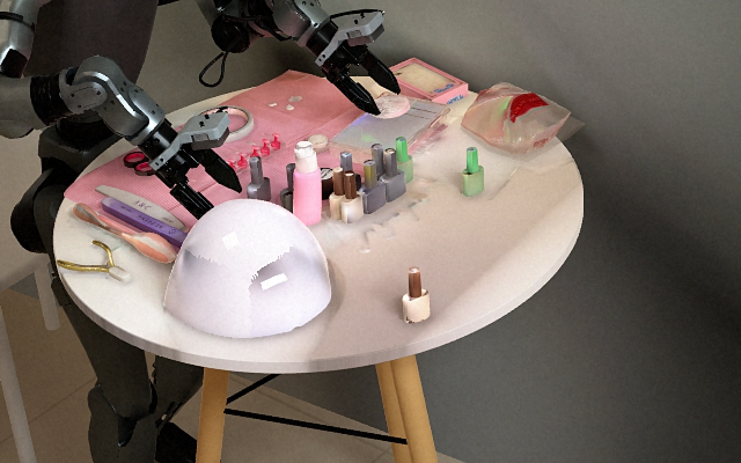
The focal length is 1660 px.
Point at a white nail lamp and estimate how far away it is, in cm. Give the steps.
Location: (234, 295)
Edges: (180, 248), (331, 298)
Span in pixels = sqrt((331 - 180)^2 + (298 - 248)^2) = 159 px
Real span ≈ 19.2 cm
Depth = focal length * real span / span in pixels = 1660 * 19.2 / 159 = 200.5 cm
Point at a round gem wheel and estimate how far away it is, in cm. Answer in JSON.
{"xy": [383, 103], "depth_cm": 235.2}
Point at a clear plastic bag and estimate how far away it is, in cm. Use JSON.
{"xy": [486, 122], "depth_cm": 233.1}
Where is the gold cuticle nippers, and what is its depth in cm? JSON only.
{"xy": [114, 273], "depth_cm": 210.7}
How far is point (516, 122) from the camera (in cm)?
228.6
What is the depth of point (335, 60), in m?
2.317
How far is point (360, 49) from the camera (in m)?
2.327
